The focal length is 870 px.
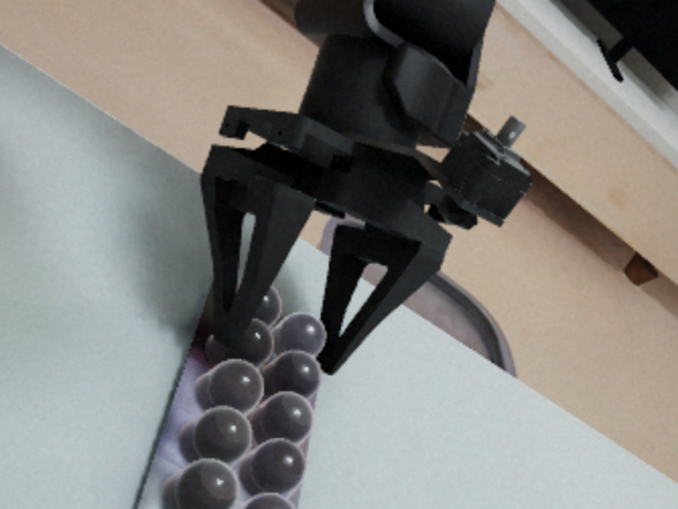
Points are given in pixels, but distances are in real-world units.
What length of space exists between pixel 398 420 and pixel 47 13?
107.6 cm

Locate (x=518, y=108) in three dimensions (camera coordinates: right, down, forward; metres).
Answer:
(0.423, -0.341, 2.043)

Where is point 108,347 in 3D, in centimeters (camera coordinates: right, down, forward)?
(-9.4, 3.9, 36.8)

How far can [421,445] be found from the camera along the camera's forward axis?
0.463 meters

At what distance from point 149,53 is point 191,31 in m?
0.176

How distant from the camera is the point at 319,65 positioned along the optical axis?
40.0cm

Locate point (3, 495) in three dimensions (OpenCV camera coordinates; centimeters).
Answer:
(-11.0, 8.0, 29.3)

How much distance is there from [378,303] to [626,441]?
1.443 meters

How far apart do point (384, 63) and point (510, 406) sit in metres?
0.267

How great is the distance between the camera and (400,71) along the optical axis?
1.246ft

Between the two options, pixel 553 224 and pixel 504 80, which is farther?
pixel 553 224

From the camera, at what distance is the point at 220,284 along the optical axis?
1.298 ft

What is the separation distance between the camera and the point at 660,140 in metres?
2.074

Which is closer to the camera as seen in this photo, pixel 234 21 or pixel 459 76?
pixel 459 76

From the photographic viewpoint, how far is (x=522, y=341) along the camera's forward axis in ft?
5.494

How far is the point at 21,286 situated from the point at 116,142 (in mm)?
130

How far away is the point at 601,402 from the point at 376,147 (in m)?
1.508

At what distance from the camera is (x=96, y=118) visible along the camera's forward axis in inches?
18.60

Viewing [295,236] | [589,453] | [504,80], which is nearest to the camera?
[295,236]

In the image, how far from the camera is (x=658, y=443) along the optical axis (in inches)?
70.59

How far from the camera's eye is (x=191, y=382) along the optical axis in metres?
0.376

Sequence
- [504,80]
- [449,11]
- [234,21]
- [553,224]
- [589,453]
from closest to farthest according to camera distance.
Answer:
[449,11]
[589,453]
[234,21]
[504,80]
[553,224]

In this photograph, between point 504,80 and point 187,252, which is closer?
point 187,252
